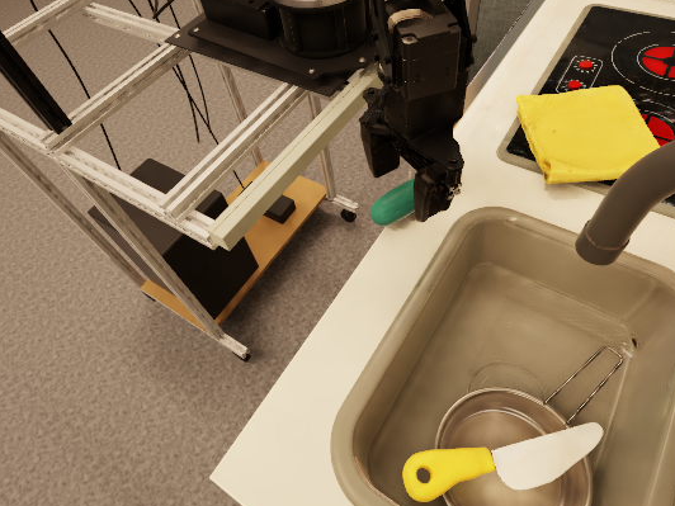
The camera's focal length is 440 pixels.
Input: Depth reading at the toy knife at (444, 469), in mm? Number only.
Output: 282
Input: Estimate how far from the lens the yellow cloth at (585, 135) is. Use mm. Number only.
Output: 379
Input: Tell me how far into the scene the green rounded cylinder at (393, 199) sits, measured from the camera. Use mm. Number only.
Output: 349
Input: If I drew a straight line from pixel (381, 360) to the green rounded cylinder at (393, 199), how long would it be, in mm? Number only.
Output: 126
